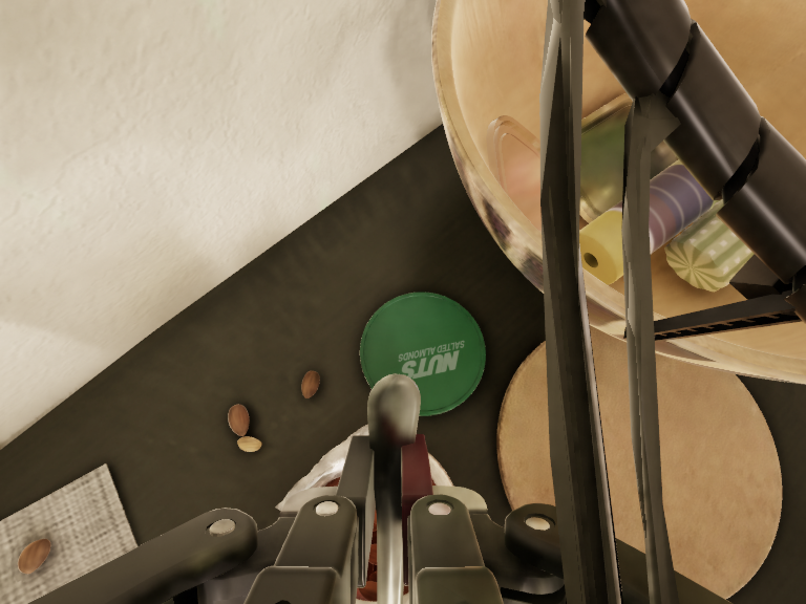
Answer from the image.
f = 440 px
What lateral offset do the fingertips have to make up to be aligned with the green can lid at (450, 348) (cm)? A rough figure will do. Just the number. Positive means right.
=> +4
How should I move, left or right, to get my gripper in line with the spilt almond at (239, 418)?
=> left
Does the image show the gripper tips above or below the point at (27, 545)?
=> above
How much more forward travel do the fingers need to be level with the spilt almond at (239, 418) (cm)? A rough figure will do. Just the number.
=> 15
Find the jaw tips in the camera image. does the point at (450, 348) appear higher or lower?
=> higher
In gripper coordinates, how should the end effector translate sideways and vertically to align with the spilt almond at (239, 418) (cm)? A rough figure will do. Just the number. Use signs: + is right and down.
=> (-10, +4)
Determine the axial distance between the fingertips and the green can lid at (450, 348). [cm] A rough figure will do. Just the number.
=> 18
